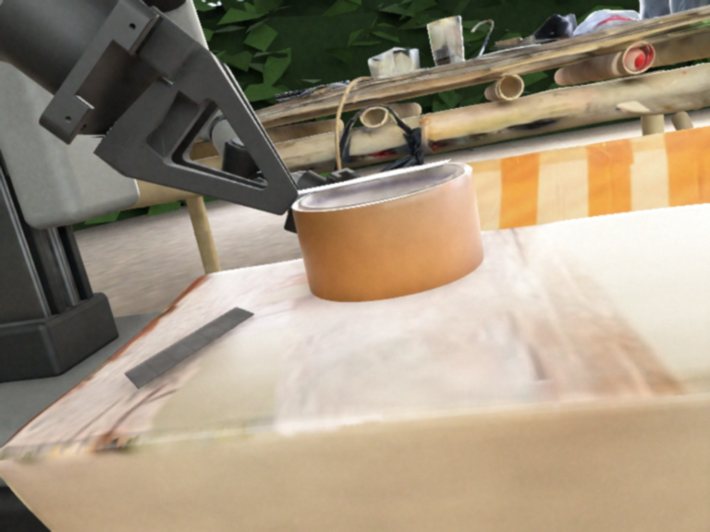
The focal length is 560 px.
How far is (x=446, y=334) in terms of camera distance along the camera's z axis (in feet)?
0.63

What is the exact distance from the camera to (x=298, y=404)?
0.17m

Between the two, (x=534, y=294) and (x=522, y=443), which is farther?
(x=534, y=294)

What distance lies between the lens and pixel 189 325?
26.4 centimetres

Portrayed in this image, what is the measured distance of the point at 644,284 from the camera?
205mm

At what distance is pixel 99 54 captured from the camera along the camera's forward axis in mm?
219

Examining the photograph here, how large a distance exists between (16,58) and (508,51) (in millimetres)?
1013

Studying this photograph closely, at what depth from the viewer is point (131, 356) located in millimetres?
241

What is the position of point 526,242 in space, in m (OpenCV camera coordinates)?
(0.085, -0.012, 0.275)

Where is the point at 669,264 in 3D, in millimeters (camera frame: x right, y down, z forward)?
(124, -1, 219)

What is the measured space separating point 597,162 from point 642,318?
0.53 meters

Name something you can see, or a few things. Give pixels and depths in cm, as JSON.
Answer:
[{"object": "tall glass", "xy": [449, 52], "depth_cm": 112.8}, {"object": "dark knife blade", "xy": [226, 320], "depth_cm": 25.2}, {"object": "curved tan stick", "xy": [354, 81], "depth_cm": 112.0}, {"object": "black strap", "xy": [414, 161], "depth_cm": 115.2}]

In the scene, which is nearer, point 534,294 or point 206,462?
point 206,462

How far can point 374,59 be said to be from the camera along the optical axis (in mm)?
1180

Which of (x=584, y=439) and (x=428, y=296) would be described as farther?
(x=428, y=296)

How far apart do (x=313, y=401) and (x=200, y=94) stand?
0.15m

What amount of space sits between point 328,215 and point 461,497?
0.12 metres

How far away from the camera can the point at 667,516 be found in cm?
17.4
